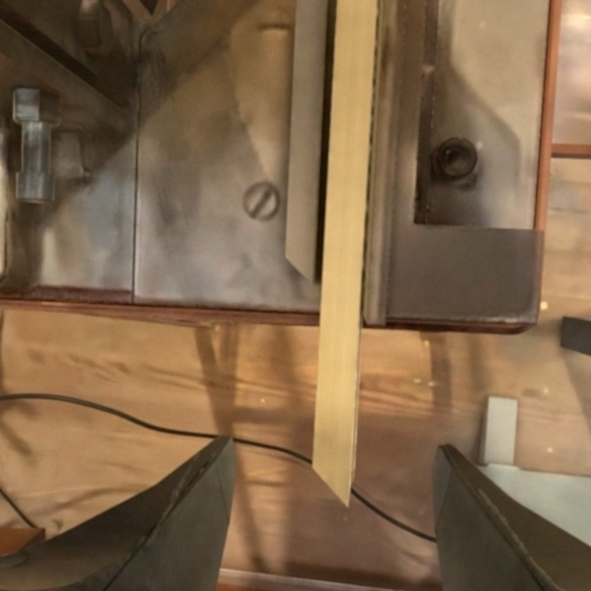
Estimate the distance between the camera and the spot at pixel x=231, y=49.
The camera is 229 mm from the spot at pixel x=231, y=49.

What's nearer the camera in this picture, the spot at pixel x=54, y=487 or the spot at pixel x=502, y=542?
Looks like the spot at pixel x=502, y=542.

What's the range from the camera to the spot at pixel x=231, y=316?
Approximately 232 mm.

